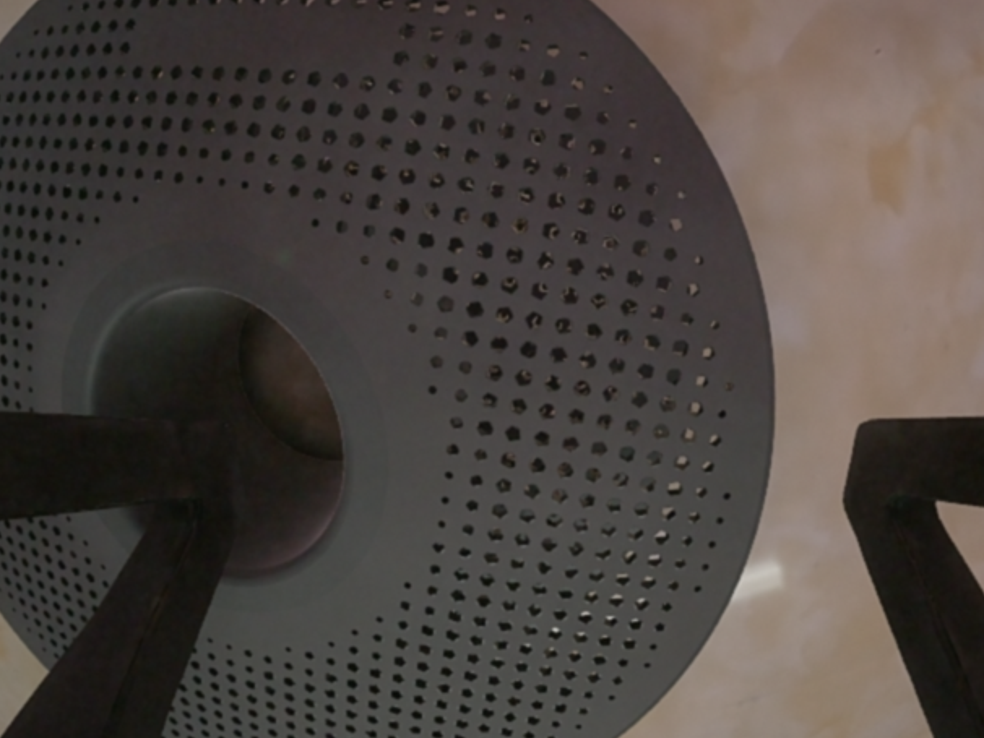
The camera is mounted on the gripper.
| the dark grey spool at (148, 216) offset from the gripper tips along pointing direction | 0.8 in |
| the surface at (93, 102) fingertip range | 4.1 in |
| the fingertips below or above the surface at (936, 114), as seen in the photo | below |
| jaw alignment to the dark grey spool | 2.7 in to the left and 1.5 in up |
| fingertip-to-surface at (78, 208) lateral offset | 3.4 in to the left |
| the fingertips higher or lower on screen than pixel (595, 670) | higher |
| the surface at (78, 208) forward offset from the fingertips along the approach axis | 0.8 in |
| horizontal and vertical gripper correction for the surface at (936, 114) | 4.4 in to the right and 2.6 in up |
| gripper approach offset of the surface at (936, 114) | 3.2 in |
